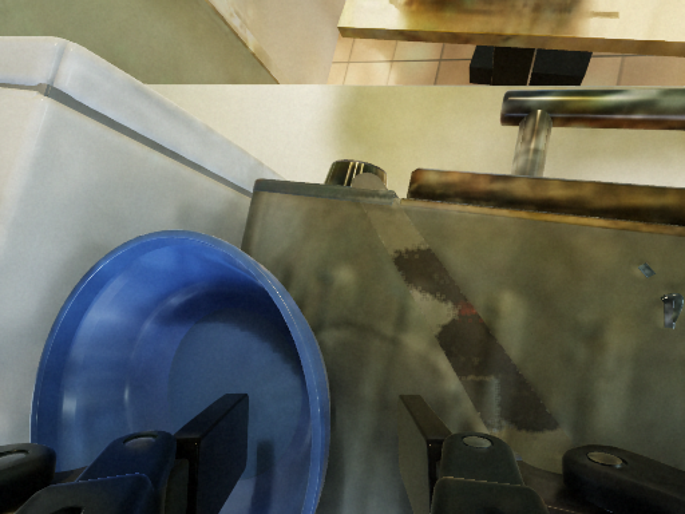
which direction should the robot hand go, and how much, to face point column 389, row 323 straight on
Right: 0.9 inches, then up: 1.2 inches.
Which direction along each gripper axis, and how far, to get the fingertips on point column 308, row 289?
Left: 0.3 inches, then up: 1.7 inches, then forward: 1.0 inches.
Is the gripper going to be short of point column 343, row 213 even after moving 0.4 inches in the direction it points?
Yep.
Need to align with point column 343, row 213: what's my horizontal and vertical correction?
Right: 0.3 inches, then up: 2.9 inches.
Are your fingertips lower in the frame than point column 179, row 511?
Nope.
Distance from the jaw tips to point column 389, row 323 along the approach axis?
0.6 inches.
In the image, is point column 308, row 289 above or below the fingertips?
Above.
